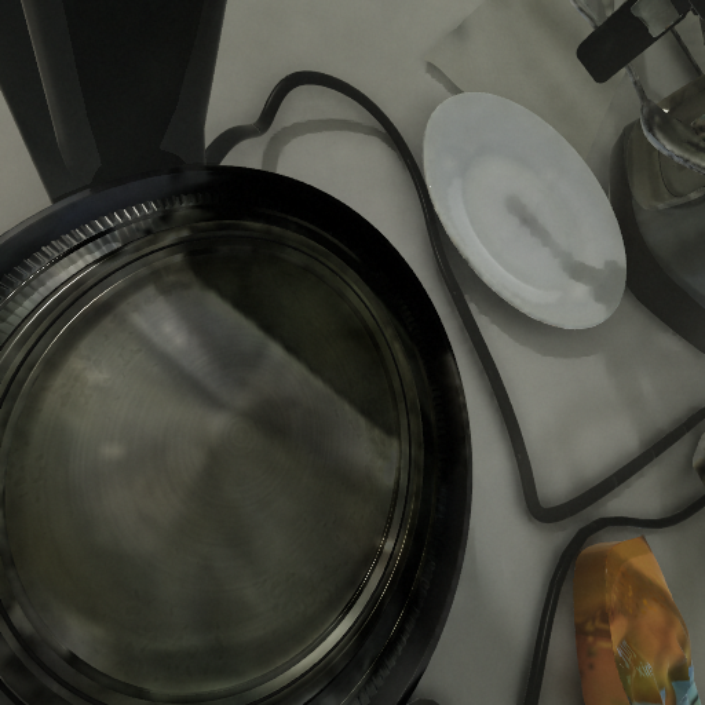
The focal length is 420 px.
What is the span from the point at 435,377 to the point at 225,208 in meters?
0.093

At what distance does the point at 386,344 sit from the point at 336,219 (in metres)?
0.050

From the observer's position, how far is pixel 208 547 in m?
0.103

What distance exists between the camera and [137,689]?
8.8cm

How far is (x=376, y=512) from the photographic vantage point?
12.4 cm

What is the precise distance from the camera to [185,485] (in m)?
0.106

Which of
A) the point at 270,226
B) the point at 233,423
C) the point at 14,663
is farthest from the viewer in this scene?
the point at 270,226

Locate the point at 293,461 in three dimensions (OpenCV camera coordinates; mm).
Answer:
(-17, 31, 119)

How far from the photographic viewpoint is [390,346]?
0.471 feet

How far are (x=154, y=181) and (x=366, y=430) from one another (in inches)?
3.83

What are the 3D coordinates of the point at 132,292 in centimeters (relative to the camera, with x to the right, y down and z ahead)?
(-6.1, -1.7, 11.7)

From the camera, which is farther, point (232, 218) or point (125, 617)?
point (232, 218)

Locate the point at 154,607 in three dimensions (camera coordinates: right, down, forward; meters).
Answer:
(-0.045, 0.058, 0.095)

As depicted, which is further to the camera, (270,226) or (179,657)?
(270,226)

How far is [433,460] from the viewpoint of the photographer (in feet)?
0.458

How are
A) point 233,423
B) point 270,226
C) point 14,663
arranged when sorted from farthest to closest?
point 270,226 > point 233,423 > point 14,663

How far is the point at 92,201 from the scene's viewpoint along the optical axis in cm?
11.3

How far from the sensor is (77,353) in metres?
0.106

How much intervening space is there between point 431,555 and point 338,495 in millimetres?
35

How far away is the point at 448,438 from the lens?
144mm

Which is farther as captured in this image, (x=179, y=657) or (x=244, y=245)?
(x=244, y=245)

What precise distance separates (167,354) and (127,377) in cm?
1.1
